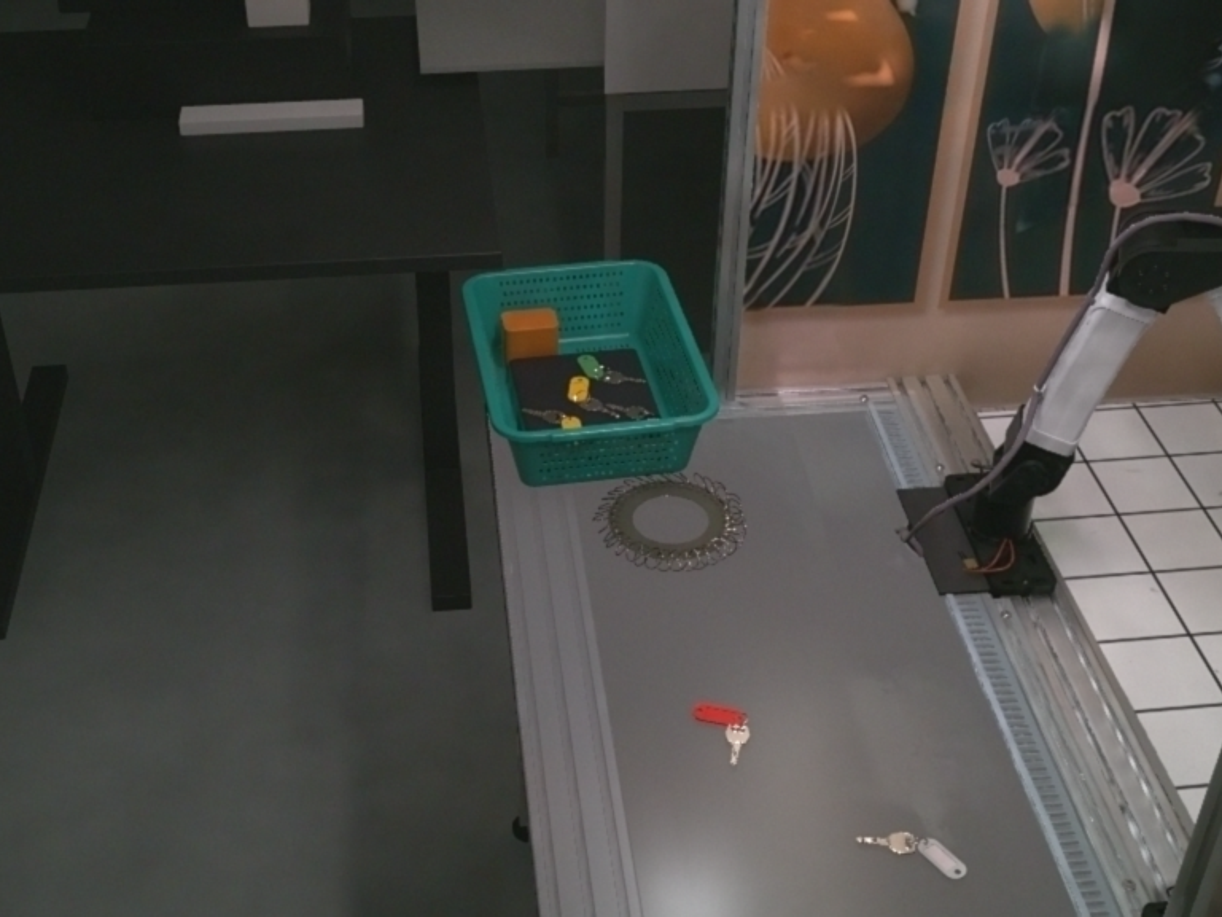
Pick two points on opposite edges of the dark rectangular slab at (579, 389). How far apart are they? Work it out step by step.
Physical span ≈ 16.6 cm
Opposite edges: (514, 396), (648, 382)
Span in pixels = √((648 − 514)² + (396 − 382)²) = 135 px
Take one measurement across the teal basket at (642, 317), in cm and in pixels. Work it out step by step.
Physical span ≈ 25.9 cm
Opposite edges: (482, 382), (701, 359)
Span in pixels = √((701 − 482)² + (382 − 359)²) = 220 px
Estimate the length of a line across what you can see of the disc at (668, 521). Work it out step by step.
Physical span ≈ 15.4 cm
Opposite edges: (608, 521), (745, 521)
Span in pixels = 745 − 608 = 137 px
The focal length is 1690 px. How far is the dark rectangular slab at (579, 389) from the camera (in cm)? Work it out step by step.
Depth = focal length × physical span ÷ span in pixels = 1690 × 16.6 ÷ 135 = 207.8 cm
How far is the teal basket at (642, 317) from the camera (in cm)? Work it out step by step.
Depth = focal length × physical span ÷ span in pixels = 1690 × 25.9 ÷ 220 = 199.0 cm
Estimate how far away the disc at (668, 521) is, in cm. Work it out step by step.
Depth = focal length × physical span ÷ span in pixels = 1690 × 15.4 ÷ 137 = 190.0 cm
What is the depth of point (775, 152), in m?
1.919
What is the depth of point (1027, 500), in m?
1.783
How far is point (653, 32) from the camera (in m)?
2.832
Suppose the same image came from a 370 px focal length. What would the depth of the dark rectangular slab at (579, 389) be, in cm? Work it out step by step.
Depth = focal length × physical span ÷ span in pixels = 370 × 16.6 ÷ 135 = 45.5 cm
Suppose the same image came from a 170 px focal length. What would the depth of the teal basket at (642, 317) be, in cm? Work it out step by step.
Depth = focal length × physical span ÷ span in pixels = 170 × 25.9 ÷ 220 = 20.0 cm
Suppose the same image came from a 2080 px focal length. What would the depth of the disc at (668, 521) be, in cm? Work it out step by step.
Depth = focal length × physical span ÷ span in pixels = 2080 × 15.4 ÷ 137 = 233.8 cm
